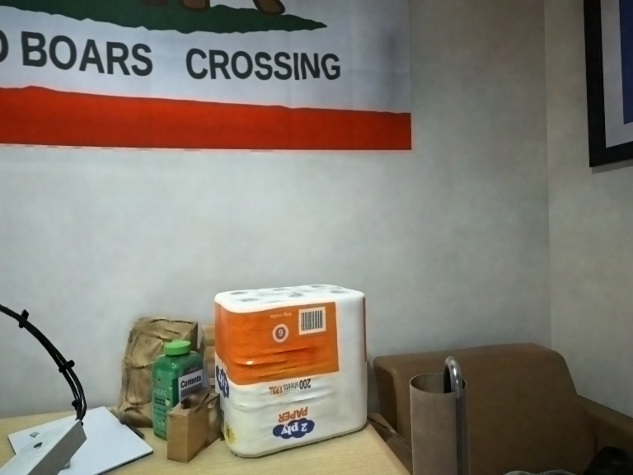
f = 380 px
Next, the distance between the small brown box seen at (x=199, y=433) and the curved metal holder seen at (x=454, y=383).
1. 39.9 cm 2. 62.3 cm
2
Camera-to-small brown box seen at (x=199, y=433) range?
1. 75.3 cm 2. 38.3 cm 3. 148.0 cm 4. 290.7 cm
1
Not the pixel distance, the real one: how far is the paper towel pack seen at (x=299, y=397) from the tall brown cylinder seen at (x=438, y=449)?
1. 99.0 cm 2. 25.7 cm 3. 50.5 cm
3
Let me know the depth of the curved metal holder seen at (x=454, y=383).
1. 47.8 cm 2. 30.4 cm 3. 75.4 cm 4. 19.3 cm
2
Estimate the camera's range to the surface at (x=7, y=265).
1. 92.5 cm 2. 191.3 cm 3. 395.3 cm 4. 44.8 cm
1
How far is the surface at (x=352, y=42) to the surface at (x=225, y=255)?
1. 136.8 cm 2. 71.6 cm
2
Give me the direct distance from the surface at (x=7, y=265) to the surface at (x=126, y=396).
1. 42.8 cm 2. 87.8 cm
1
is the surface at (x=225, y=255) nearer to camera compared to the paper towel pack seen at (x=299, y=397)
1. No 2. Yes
1
